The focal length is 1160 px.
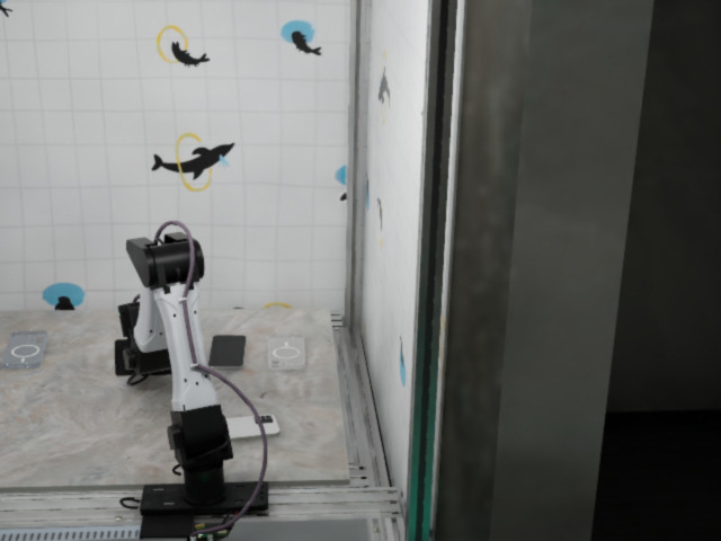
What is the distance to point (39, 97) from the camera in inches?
93.90

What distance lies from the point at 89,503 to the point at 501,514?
0.79 meters

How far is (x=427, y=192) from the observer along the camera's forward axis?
1.40m

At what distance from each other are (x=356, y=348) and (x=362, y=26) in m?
0.67

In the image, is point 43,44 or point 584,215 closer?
point 584,215

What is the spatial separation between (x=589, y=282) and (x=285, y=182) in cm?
75.6

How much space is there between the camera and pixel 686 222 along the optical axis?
3396 mm

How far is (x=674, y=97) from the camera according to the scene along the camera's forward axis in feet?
10.66

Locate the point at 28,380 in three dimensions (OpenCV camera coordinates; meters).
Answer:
(-0.637, 0.211, 2.229)

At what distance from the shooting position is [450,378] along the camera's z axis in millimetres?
2631

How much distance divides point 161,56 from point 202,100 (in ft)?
0.40

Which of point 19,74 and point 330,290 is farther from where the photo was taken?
point 330,290

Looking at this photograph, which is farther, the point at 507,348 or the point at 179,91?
the point at 179,91

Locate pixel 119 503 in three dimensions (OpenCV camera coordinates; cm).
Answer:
(-38.3, 37.1, 185.0)

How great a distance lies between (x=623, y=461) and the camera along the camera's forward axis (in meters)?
3.48

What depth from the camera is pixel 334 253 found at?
2565 millimetres

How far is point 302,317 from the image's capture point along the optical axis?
2530 millimetres
